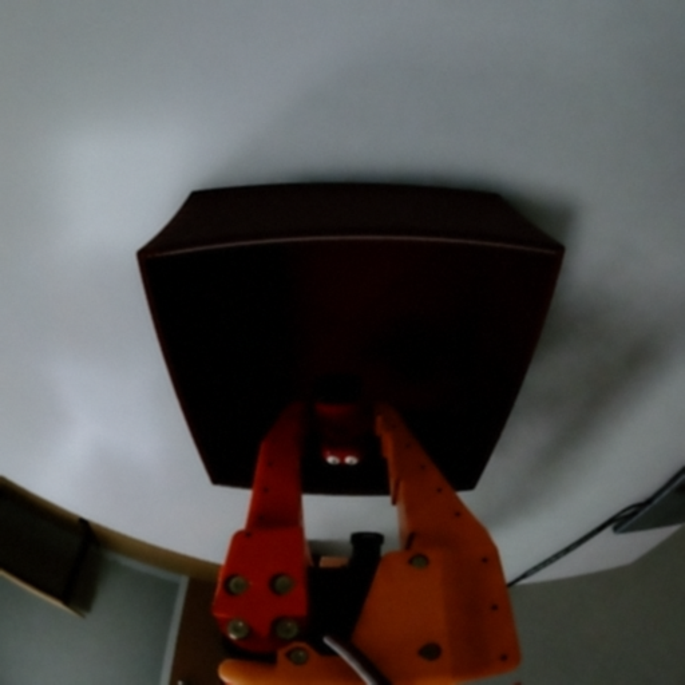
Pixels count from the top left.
Measured from the camera, the point at (674, 535) is 538 millimetres away.
Straight-line distance, the point at (674, 535) to the point at (177, 547): 1108 millimetres.
The estimated depth of the point at (510, 539) from the camera is 305 millimetres.
The depth of the point at (604, 579) is 686 millimetres.
The point at (329, 220) appears at a camera distance of 88 millimetres.
The distance between the lens and the point at (394, 71) is 98 millimetres.
From the lens, the point at (502, 131) is about 109 millimetres away.
The z-distance from the camera to the point at (177, 547) is 319 millimetres.
